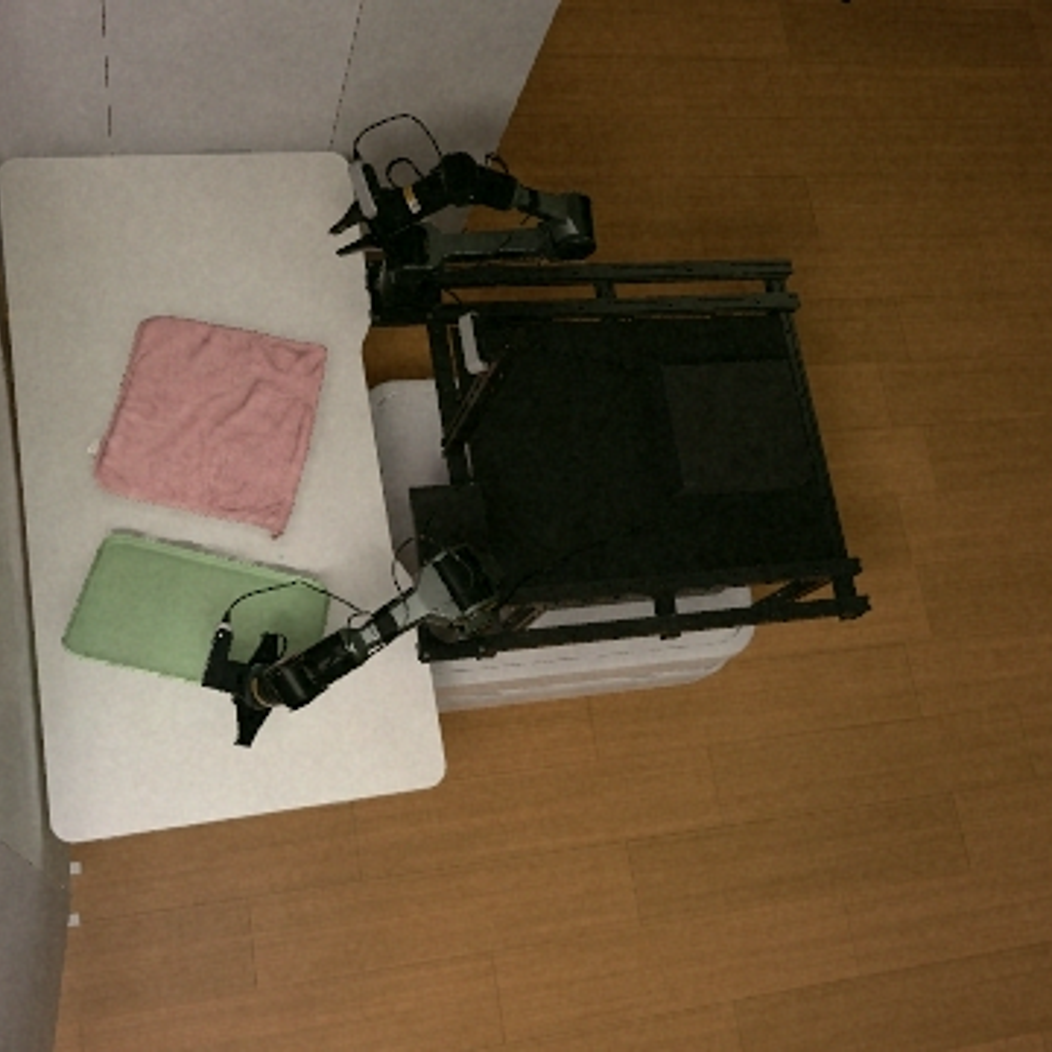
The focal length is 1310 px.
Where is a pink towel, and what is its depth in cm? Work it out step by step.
Position in the image: (220, 401)
Edge pixels: (119, 392), (309, 445)
Apparent span = √((309 − 119)² + (445 − 392)²) = 197 px
Actual span ≈ 32.9 cm
Distance = focal length × actual span ÷ apparent span = 1310 × 32.9 ÷ 197 = 218.8 cm
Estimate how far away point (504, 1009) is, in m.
2.80
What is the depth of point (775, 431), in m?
2.39
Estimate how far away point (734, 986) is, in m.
2.93
